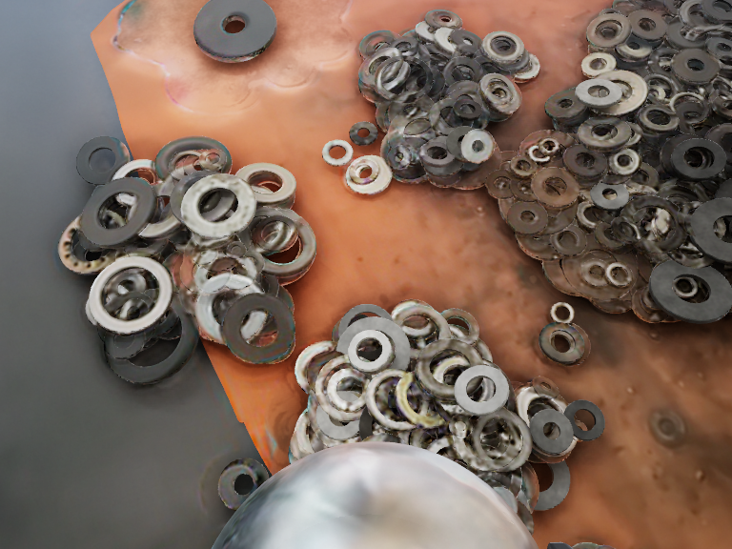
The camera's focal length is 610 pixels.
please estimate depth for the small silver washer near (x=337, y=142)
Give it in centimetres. 23.0
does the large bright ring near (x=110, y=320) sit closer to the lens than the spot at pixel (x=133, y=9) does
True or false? true
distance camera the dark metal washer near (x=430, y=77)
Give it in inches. 9.1
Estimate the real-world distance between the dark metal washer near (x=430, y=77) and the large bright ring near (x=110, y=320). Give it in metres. 0.145
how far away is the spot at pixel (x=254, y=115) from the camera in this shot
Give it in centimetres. 24.1
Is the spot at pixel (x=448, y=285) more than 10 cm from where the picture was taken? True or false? true
